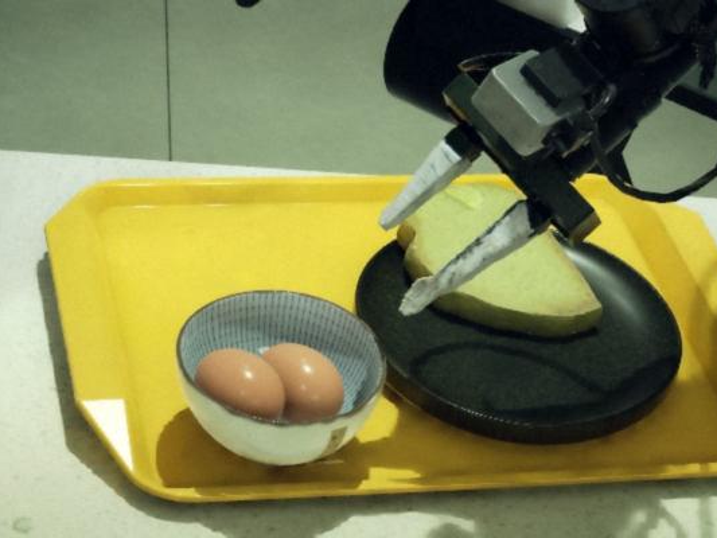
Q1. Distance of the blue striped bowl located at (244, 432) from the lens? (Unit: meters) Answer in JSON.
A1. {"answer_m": 1.19}

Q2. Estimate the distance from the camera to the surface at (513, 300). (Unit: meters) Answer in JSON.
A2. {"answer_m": 1.36}

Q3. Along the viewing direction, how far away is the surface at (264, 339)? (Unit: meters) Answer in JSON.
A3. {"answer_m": 1.28}

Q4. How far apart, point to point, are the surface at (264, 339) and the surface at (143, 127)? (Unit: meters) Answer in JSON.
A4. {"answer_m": 1.79}

